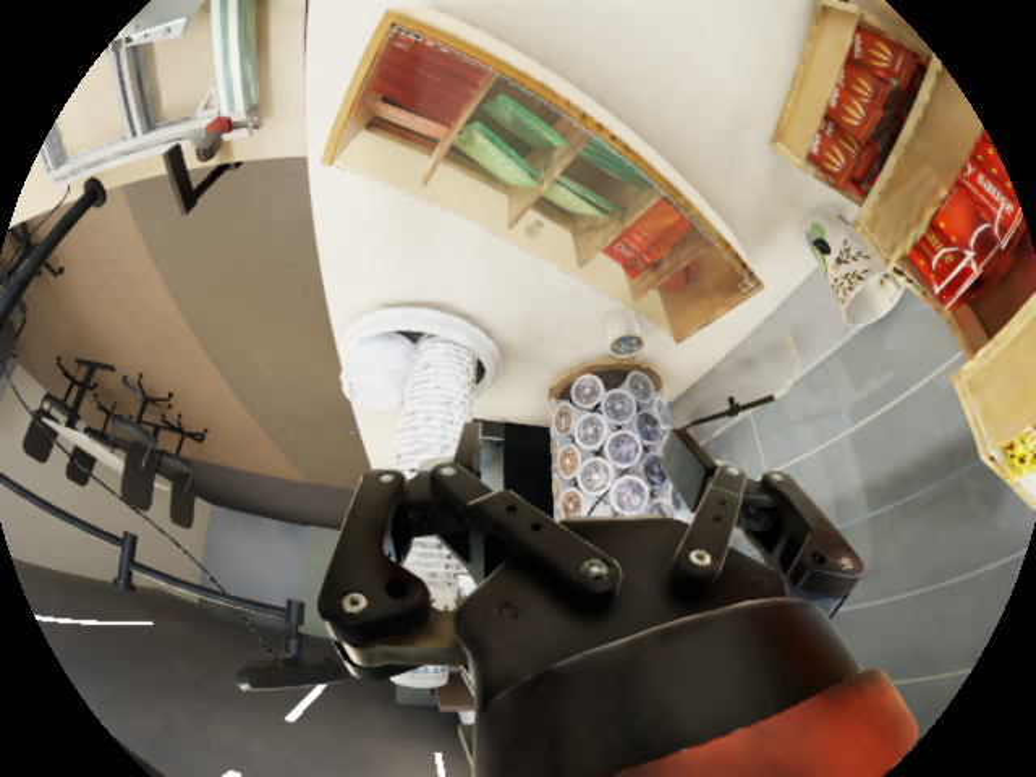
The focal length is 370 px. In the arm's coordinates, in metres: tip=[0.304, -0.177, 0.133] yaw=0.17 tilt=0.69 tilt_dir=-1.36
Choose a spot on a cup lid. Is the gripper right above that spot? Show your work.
Cup lid: at (373, 390)
Where the gripper would land: (551, 236)
Error right in the image ≈ -0.196 m
Error up in the image ≈ -0.242 m
Image right, in the arm's axes = (cos(yaw), sin(yaw)) = (cos(0.17), sin(0.17)) = (0.986, 0.169)
Image up, in the arm's axes = (-sin(yaw), cos(yaw)) = (-0.169, 0.986)
Move = error right · image right + error up · image up = -0.196 · (0.986, 0.169) + (-0.242) · (-0.169, 0.986) = (-0.152, -0.272) m
Goal = tip + move = (0.304, -0.177) + (-0.152, -0.272) = (0.152, -0.449) m
Distance to move = √((-0.152)² + (-0.272)²) = 0.312 m
Lined up (within 0.02 m)? 0.312 ≥ 0.02, so no
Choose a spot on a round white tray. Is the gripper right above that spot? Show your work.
Round white tray: at (442, 322)
Where the gripper would land: (551, 236)
Error right in the image ≈ -0.104 m
Error up in the image ≈ -0.189 m
Image right, in the arm's axes = (cos(yaw), sin(yaw)) = (cos(0.17), sin(0.17)) = (0.986, 0.169)
Image up, in the arm's axes = (-sin(yaw), cos(yaw)) = (-0.169, 0.986)
Move = error right · image right + error up · image up = -0.104 · (0.986, 0.169) + (-0.189) · (-0.169, 0.986) = (-0.071, -0.204) m
Goal = tip + move = (0.304, -0.177) + (-0.071, -0.204) = (0.233, -0.381) m
Distance to move = √((-0.071)² + (-0.204)²) = 0.216 m
Lined up (within 0.02 m)? 0.216 ≥ 0.02, so no
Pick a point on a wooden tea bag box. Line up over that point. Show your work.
Wooden tea bag box: at (437, 149)
Where the gripper would land: (551, 236)
Error right in the image ≈ -0.077 m
Error up in the image ≈ 0.066 m
Image right, in the arm's axes = (cos(yaw), sin(yaw)) = (cos(0.17), sin(0.17)) = (0.986, 0.169)
Image up, in the arm's axes = (-sin(yaw), cos(yaw)) = (-0.169, 0.986)
Move = error right · image right + error up · image up = -0.077 · (0.986, 0.169) + 0.066 · (-0.169, 0.986) = (-0.087, 0.052) m
Goal = tip + move = (0.304, -0.177) + (-0.087, 0.052) = (0.217, -0.125) m
Distance to move = √((-0.087)² + 0.052²) = 0.101 m
Already lined up (within 0.02 m)? 0.101 ≥ 0.02, so no
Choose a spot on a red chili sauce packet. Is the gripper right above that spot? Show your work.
Red chili sauce packet: at (842, 165)
Where the gripper would land: (551, 236)
Error right in the image ≈ 0.237 m
Error up in the image ≈ 0.112 m
Image right, in the arm's axes = (cos(yaw), sin(yaw)) = (cos(0.17), sin(0.17)) = (0.986, 0.169)
Image up, in the arm's axes = (-sin(yaw), cos(yaw)) = (-0.169, 0.986)
Move = error right · image right + error up · image up = 0.237 · (0.986, 0.169) + 0.112 · (-0.169, 0.986) = (0.215, 0.150) m
Goal = tip + move = (0.304, -0.177) + (0.215, 0.150) = (0.519, -0.027) m
Distance to move = √(0.215² + 0.150²) = 0.262 m
Lined up (within 0.02 m)? 0.262 ≥ 0.02, so no
